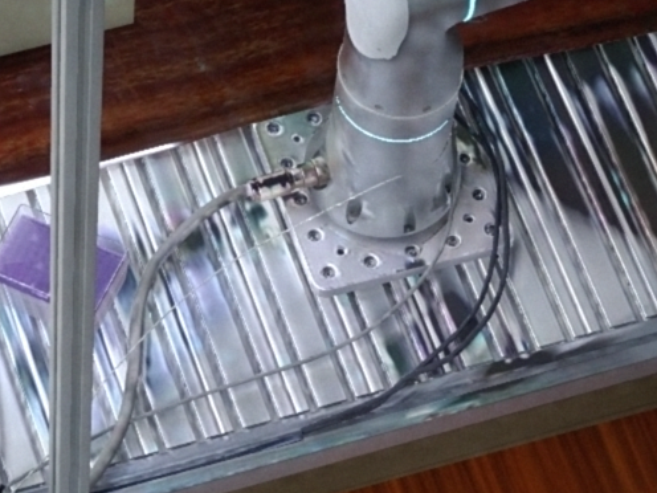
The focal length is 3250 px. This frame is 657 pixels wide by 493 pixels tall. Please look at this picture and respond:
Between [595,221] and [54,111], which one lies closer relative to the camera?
[54,111]

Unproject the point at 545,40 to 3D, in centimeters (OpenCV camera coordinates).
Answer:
(23.5, -22.4, 353.1)

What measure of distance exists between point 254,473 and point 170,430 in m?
0.096

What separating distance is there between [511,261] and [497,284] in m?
0.032

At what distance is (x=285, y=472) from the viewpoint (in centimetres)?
328.2

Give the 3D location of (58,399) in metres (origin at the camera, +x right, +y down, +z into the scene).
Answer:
(-0.242, 0.137, 2.916)

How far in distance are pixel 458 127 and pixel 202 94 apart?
0.904 ft

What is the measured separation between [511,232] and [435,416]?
0.227 meters

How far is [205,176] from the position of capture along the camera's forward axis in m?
3.418

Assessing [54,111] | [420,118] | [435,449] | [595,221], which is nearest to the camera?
[54,111]

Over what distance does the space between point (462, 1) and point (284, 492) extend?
1164 millimetres

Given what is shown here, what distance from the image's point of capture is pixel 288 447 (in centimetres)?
326.2

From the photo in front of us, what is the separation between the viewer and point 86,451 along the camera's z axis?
3020 mm

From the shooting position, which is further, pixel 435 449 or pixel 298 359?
pixel 435 449

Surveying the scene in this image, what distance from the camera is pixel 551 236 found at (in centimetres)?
341.3

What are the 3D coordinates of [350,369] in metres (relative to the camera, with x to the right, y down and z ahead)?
(0.022, 0.125, 3.313)

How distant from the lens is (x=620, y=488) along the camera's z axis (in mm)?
3380

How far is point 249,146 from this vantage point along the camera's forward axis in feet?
11.331

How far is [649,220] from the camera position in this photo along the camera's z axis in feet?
11.263

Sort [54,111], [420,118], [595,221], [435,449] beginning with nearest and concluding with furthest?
[54,111] < [420,118] < [595,221] < [435,449]

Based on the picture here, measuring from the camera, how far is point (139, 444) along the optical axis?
325.3 cm

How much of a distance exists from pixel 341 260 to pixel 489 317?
166 mm
